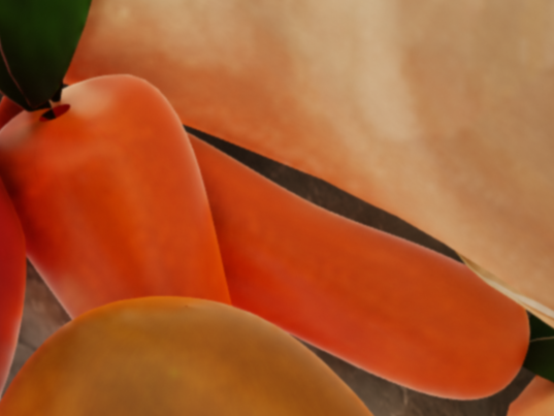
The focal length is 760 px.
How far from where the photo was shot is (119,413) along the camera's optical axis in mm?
69

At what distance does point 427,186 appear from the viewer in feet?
0.427

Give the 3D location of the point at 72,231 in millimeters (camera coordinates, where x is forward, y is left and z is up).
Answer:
(116, 32, -4)

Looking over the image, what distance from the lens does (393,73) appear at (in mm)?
108

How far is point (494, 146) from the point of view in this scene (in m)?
0.103

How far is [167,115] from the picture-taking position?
0.122m

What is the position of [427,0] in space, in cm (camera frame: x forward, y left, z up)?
(9.0, -1.6, 2.3)

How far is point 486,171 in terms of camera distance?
0.359ft

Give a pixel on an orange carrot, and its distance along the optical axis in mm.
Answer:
(107, 200), 114 mm

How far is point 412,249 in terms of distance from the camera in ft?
0.572

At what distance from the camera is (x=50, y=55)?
0.112m

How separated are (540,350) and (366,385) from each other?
46 mm

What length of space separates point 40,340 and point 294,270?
0.063 meters
